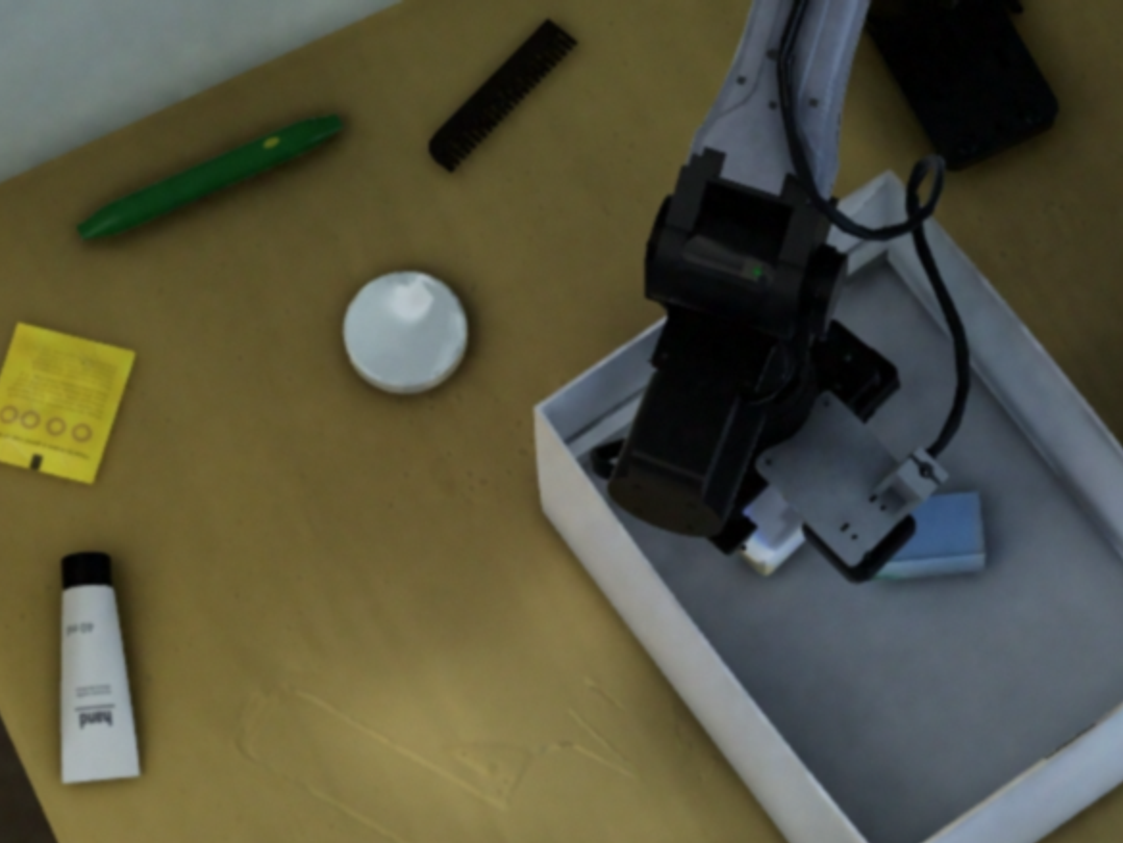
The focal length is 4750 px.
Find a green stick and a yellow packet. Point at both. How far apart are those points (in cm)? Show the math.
Green stick: pixel (206, 172), depth ≈ 250.1 cm
Yellow packet: pixel (62, 418), depth ≈ 246.9 cm
Difference across the image ≈ 14.9 cm
Depth difference = 250.1 - 246.9 = 3.2 cm
Distance = sqrt(difference across the image^2 + depth difference^2) = sqrt(14.9^2 + 3.2^2) = 15.2 cm
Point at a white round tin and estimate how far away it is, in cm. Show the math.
Position in the image: (400, 312)
Edges: (344, 332), (467, 332)
Apparent size = 467 - 344 = 123 px
Real size ≈ 6.4 cm
Depth = focal length * real size / apparent size = 4750 * 6.4 / 123 = 247.2 cm
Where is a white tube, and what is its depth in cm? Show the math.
Position in the image: (85, 674)
Edges: (79, 552), (101, 779)
Apparent size = sqrt((101 - 79)^2 + (779 - 552)^2) = 228 px
Real size ≈ 11.6 cm
Depth = focal length * real size / apparent size = 4750 * 11.6 / 228 = 241.7 cm
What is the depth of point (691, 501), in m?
2.159
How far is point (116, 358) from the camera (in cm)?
248.1
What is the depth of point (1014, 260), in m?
2.480
